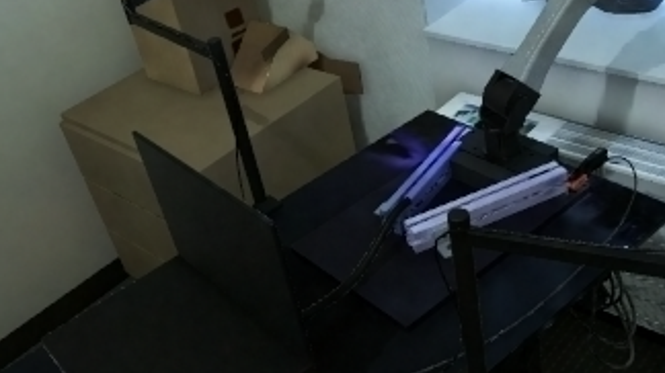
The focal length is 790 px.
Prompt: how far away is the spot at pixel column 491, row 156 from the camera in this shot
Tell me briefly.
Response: Approximately 1.42 meters.

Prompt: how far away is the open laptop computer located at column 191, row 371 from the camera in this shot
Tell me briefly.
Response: Approximately 1.07 meters.

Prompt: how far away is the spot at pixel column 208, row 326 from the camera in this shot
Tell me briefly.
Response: Approximately 1.13 meters.

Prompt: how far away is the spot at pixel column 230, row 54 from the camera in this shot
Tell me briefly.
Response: Approximately 2.25 meters.

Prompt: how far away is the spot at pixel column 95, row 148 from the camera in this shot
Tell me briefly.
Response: Approximately 2.20 meters.

